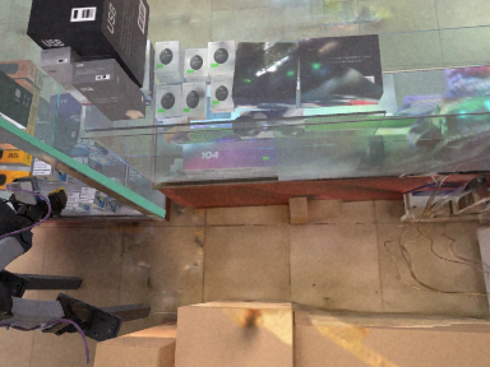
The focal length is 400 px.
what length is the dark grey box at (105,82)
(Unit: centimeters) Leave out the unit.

17.9

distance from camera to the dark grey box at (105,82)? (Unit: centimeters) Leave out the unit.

74.2

